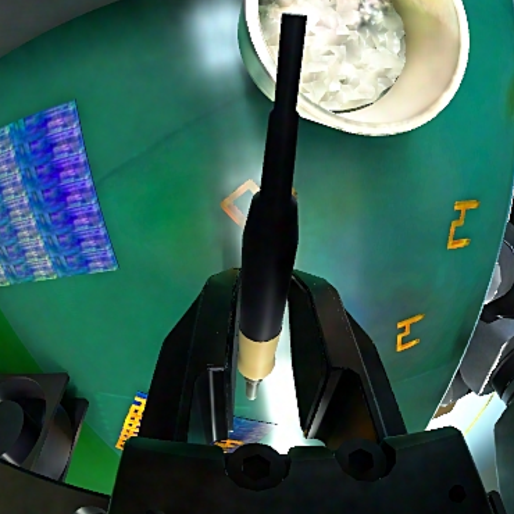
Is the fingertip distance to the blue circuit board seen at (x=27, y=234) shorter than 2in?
no
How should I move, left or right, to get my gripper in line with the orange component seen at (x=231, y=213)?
left
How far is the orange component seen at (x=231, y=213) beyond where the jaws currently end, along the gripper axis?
6cm
